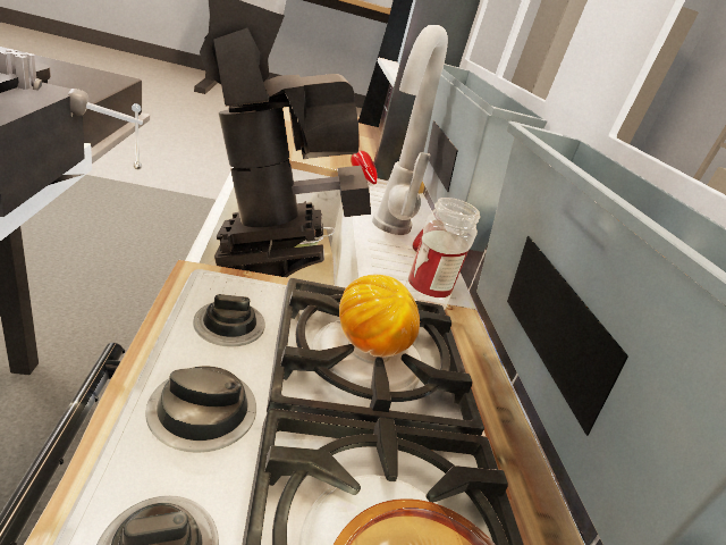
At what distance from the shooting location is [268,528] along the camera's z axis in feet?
0.718

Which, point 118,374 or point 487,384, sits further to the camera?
point 487,384

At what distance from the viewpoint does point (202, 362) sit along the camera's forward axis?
0.974 feet

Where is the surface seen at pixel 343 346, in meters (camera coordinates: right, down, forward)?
(-0.013, 0.049, 0.312)

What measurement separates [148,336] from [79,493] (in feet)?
0.395

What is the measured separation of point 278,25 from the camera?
1.195 feet

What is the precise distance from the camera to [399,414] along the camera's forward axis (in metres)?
0.285

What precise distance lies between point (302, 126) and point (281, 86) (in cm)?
3.7

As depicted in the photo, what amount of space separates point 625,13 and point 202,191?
1.662 meters

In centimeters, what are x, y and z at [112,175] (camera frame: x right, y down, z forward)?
(-90.3, -35.0, 170.9)

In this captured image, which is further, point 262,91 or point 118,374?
point 262,91

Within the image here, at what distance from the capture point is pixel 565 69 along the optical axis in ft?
1.227

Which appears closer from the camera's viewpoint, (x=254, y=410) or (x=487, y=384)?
(x=254, y=410)

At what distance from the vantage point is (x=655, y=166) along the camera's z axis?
26.4 centimetres

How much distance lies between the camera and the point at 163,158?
6.412ft

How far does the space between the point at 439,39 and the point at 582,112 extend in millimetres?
148

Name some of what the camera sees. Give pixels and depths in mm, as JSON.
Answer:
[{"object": "clear container", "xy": [446, 254], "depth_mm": 401}, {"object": "orange pumpkin", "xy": [381, 311], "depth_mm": 300}, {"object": "black bar handle", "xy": [20, 506], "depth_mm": 246}, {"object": "tap spout", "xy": [430, 50], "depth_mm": 402}, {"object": "knob", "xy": [234, 323], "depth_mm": 319}]

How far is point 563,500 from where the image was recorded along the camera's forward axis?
28.8 cm
